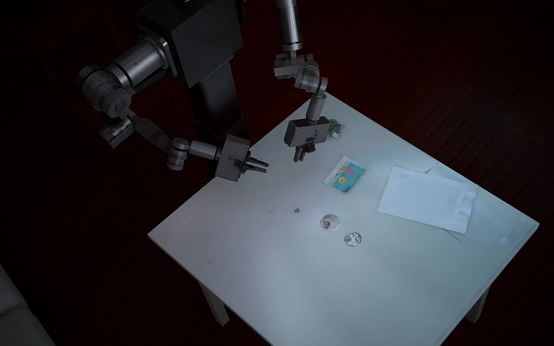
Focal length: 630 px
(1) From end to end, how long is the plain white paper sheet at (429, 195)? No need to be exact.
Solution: Approximately 0.3 m
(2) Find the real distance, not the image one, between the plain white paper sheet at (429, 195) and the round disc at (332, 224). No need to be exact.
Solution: Approximately 0.4 m
